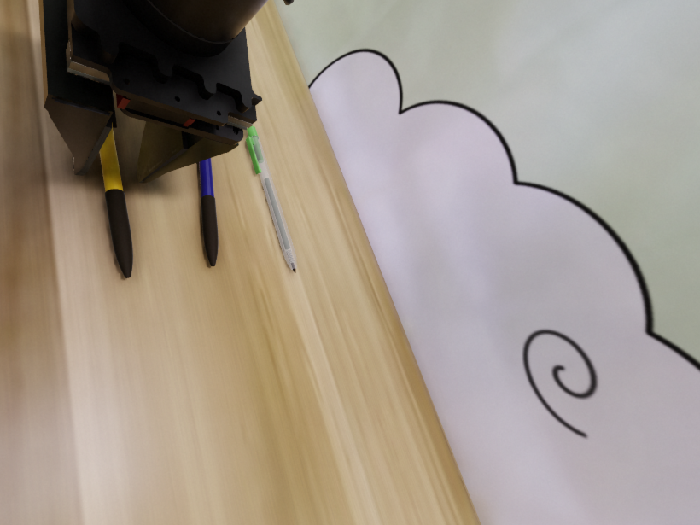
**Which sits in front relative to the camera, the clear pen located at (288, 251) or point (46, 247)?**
point (46, 247)

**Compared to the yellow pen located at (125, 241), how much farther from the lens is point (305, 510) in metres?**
0.043 meters

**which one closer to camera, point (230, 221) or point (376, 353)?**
point (230, 221)

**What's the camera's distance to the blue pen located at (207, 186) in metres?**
0.220 meters

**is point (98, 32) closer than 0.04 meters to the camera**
no

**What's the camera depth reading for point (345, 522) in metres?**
0.221 meters

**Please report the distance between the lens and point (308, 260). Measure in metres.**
0.296 meters

